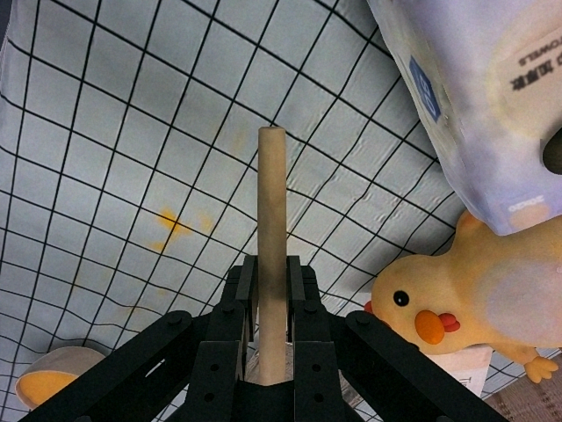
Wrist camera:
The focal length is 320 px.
how far apart the spot at [542, 155] and the spot at [475, 318]
Use metres.
Around 0.148 m
How much deeper does the spot at [508, 81] sit in the image than the spot at [341, 350] in metres?
Around 0.054 m
I want to know how far the spot at [540, 154] is from the camera. Use metres.
Around 0.187 m
How much distance separates the camera from the spot at [475, 318] in metres?
Around 0.269 m
Could you tell me how far apart the spot at [508, 81] and the spot at [316, 301] really are in metres?
Around 0.154 m
